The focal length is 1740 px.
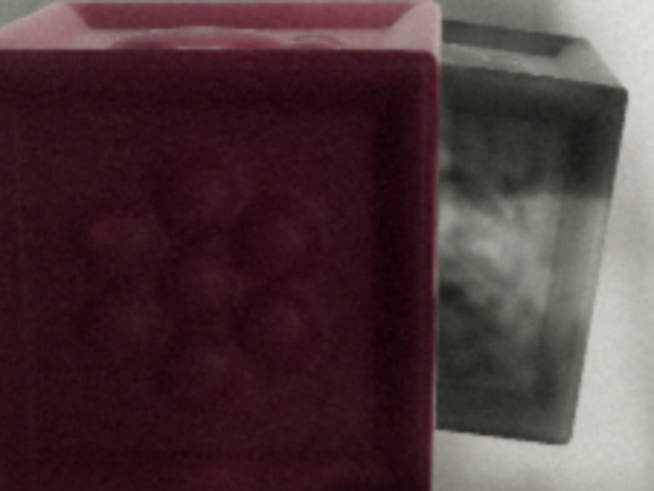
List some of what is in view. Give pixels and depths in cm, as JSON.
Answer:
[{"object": "dark pink block", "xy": [213, 294], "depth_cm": 19.6}]

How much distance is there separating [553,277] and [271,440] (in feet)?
0.214

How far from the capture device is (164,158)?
0.194 meters

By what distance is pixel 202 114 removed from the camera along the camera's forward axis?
7.57 inches

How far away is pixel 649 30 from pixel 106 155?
12.8cm

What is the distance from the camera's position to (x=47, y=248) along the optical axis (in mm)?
197

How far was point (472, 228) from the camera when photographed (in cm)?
24.8

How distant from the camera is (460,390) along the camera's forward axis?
0.836 feet

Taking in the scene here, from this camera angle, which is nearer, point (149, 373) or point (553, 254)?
point (149, 373)

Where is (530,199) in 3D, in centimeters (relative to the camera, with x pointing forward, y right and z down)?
(24.8, 2.9, -0.7)

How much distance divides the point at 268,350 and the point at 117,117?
31 millimetres

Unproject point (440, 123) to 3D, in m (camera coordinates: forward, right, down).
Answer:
(0.246, 0.016, -0.017)

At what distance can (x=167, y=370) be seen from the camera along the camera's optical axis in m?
0.199

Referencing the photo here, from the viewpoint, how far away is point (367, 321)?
19.7cm

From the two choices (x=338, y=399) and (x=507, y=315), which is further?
(x=507, y=315)

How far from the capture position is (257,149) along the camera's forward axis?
0.193 meters
